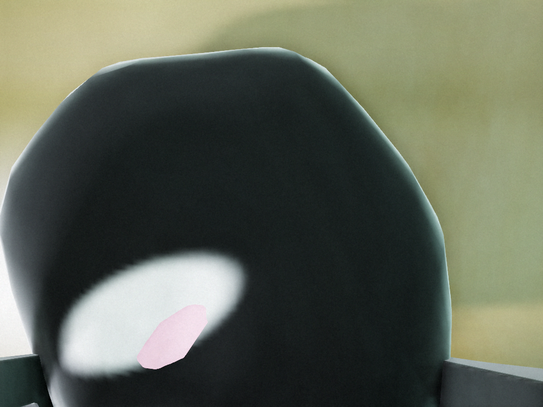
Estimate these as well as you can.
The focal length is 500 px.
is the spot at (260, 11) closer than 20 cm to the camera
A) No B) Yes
B
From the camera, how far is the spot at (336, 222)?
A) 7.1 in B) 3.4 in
B
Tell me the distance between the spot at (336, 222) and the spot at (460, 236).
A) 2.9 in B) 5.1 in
A
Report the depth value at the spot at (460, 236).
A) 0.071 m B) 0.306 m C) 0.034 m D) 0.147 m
D
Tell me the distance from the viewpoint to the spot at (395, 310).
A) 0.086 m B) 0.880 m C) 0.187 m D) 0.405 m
A
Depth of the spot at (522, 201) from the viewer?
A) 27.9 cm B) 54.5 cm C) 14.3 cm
C
